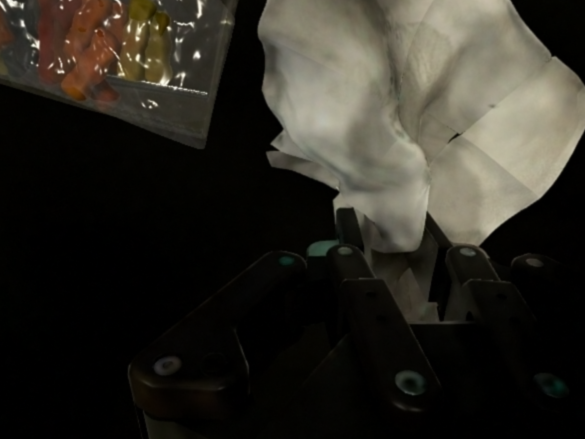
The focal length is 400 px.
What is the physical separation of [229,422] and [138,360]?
2.2 cm

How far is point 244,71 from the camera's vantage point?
202 mm

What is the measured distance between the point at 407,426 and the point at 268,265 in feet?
0.198

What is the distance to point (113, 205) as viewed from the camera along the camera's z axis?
0.252 meters

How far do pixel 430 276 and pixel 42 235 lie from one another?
0.826ft

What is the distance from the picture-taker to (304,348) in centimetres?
26.8

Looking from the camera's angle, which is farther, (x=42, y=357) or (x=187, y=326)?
(x=42, y=357)

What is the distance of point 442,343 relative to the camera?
8.9cm

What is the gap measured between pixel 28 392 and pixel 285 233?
253 mm

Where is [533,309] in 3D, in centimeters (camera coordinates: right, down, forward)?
(7.2, 2.7, 11.6)

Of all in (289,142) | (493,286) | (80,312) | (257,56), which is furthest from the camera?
(80,312)

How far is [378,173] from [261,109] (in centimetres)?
8.9

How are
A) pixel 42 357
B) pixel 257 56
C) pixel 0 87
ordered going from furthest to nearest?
1. pixel 42 357
2. pixel 0 87
3. pixel 257 56

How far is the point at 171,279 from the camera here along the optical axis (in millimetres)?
267

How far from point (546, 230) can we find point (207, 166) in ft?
0.600

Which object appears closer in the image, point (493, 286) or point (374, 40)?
point (493, 286)

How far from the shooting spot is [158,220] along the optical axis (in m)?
0.249

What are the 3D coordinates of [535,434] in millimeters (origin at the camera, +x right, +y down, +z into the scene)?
(42, 37, 67)

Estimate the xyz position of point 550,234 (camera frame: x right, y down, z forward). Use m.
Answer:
(0.133, 0.008, 0.202)

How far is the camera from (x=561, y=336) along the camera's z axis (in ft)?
0.383

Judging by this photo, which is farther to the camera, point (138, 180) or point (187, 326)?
point (138, 180)

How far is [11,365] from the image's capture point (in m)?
0.325

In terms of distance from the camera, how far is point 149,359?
3.20 inches
